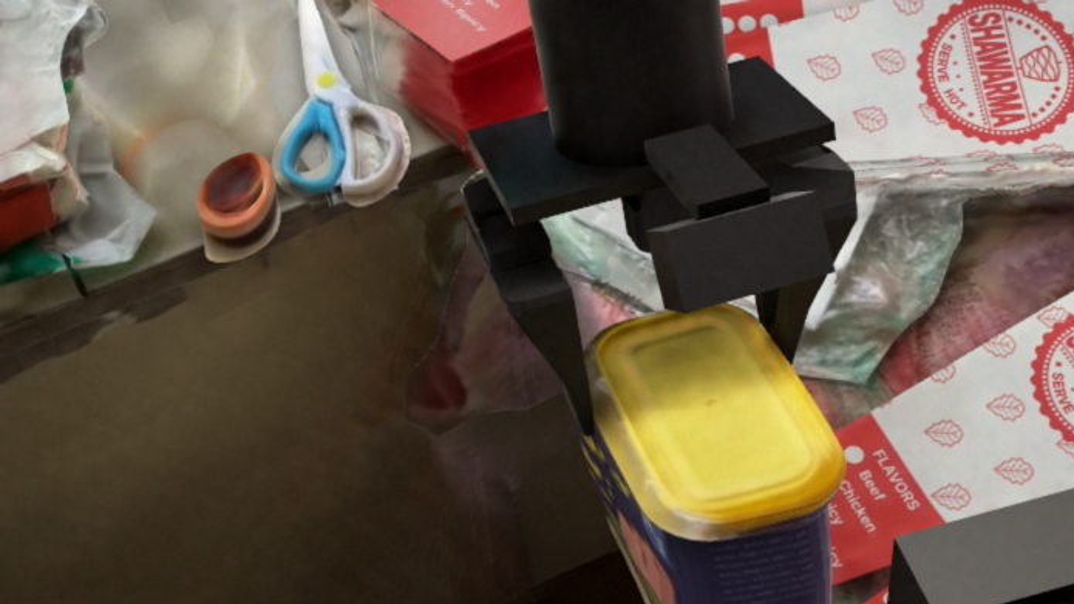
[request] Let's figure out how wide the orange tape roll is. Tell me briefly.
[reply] Edge to edge, the orange tape roll spans 3.9 centimetres.
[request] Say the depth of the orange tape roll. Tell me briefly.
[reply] The camera is separated from the orange tape roll by 76.2 centimetres.
